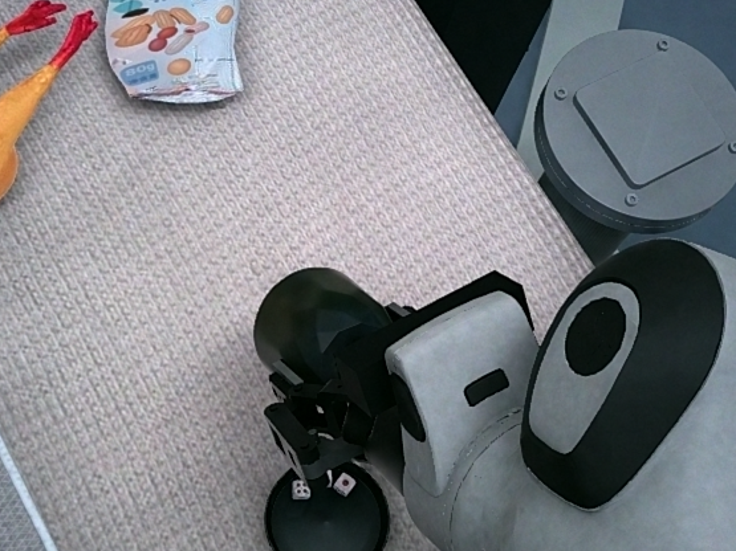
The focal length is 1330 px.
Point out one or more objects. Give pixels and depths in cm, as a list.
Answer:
- white snack bag (147, 16): 95.9 cm

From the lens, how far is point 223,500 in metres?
0.876

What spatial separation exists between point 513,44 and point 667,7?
1.996ft

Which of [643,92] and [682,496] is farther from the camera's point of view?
[643,92]

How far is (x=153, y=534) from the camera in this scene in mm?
861

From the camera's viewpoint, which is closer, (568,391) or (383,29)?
(568,391)

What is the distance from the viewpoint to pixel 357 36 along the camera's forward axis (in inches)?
40.00

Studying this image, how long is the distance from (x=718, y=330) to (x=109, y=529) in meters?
0.492

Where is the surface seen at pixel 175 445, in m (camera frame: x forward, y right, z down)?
(0.884, -0.128, 0.113)

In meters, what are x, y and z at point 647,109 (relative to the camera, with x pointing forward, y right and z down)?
(1.276, 0.267, -0.159)

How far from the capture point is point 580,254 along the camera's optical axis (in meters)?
0.980

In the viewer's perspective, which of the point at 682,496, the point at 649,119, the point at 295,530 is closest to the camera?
the point at 682,496

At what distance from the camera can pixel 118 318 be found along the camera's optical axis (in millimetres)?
909

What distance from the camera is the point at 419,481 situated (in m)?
0.598

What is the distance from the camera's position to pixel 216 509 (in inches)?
34.38

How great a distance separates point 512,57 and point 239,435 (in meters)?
0.707

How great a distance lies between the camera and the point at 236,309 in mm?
924
